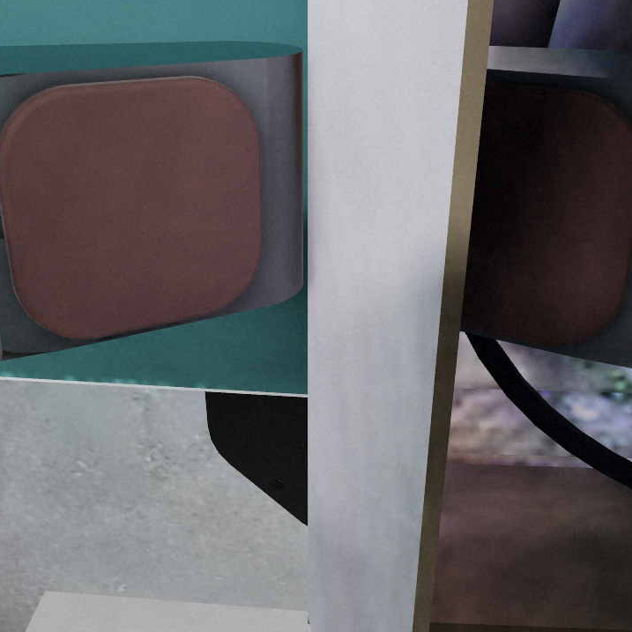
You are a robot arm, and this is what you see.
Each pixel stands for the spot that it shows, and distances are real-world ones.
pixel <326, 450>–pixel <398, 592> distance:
3.7 cm
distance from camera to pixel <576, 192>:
9.2 cm
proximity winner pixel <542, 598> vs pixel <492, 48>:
Pixel <492, 48>
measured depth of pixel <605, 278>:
9.4 cm
